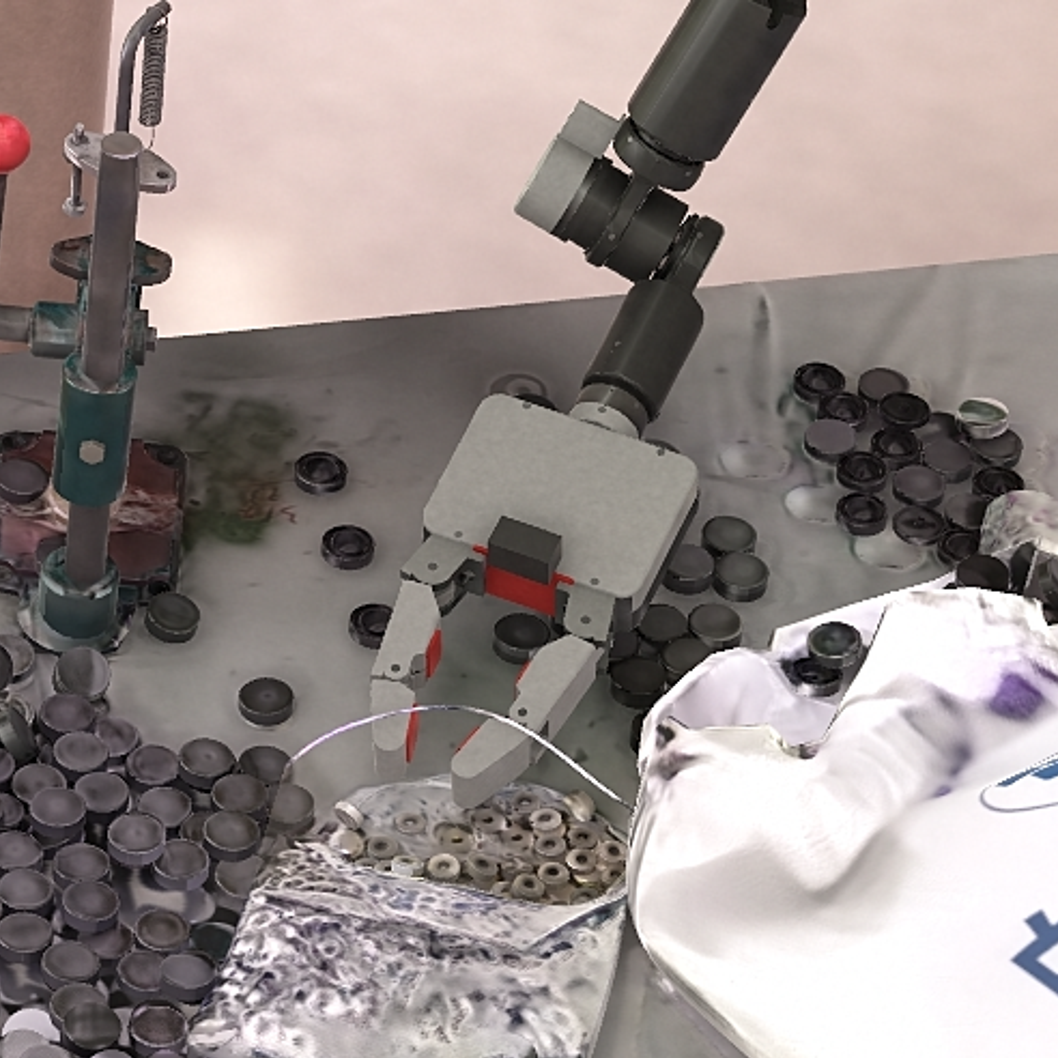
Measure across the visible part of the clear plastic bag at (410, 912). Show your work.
Physical size ≈ 22.4 cm
Edge pixels: (258, 862), (612, 980)
Size in pixels = √((612 − 258)² + (980 − 862)²) = 373 px
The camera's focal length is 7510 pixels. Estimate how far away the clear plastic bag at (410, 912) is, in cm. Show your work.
Depth = focal length × physical size / size in pixels = 7510 × 22.4 / 373 = 451.0 cm
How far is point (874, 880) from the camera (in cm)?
441.2
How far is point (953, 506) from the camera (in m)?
4.77
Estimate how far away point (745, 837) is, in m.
4.44
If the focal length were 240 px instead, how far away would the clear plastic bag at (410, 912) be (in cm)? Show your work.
Depth = focal length × physical size / size in pixels = 240 × 22.4 / 373 = 14.4 cm
